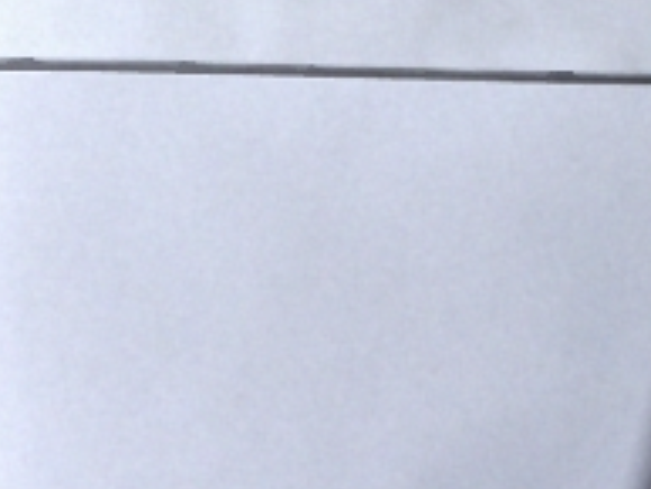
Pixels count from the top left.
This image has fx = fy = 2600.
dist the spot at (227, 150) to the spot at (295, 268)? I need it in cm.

0.7

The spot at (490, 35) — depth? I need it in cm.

13.3

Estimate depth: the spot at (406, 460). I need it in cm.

13.3

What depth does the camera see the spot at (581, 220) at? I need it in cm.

13.4

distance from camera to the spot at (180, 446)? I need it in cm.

13.2

